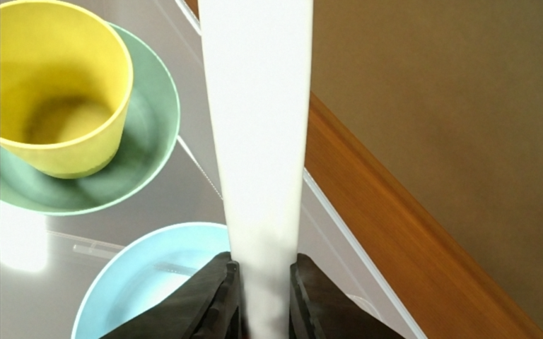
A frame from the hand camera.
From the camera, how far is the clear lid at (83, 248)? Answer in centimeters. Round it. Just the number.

24

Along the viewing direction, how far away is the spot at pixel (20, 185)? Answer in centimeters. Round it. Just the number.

25

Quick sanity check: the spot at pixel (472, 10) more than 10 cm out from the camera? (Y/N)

Y

